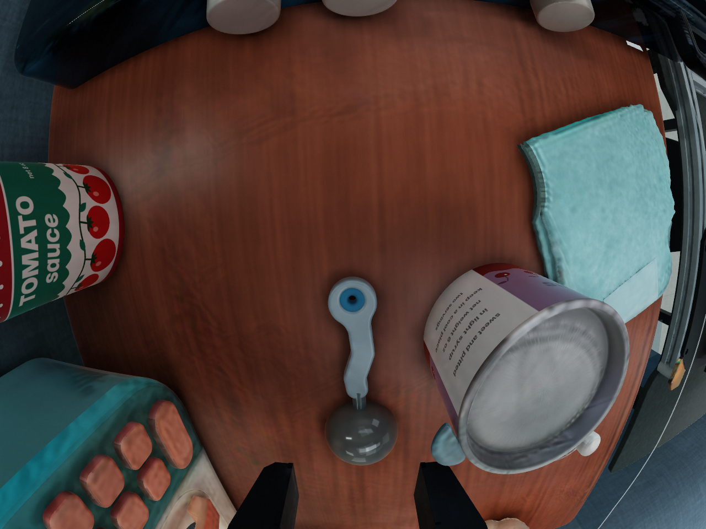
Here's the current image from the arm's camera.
Operator: Which is closest to the camera between the purple can at (464, 323) and the point at (392, 430)?
Robot: purple can at (464, 323)
Operator: Find the depth of the light turquoise folded cloth at (581, 212). [centimetres] Number only.
Robot: 10.6
Operator: Estimate the camera's range to the grey round utensil at (374, 431). [centimetres] Number only.
Robot: 12.1
